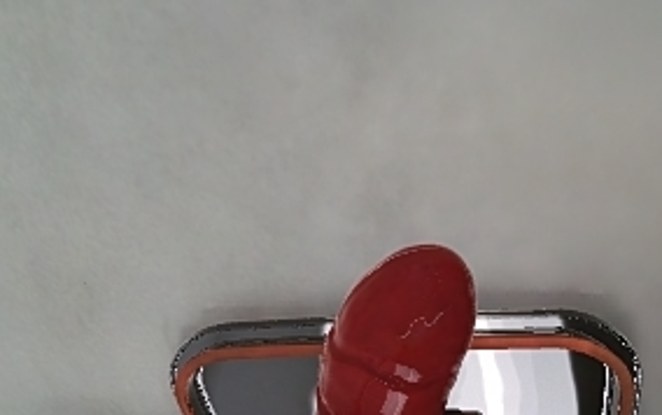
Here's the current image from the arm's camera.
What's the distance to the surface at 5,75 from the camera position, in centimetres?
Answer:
20.7 centimetres
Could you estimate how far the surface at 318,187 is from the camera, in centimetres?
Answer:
20.3 centimetres
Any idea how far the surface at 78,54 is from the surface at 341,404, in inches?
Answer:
6.5 inches
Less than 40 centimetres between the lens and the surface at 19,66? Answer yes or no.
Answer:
yes
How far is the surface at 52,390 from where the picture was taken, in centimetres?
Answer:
29.0 centimetres
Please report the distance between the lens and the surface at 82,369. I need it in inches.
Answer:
11.0 inches
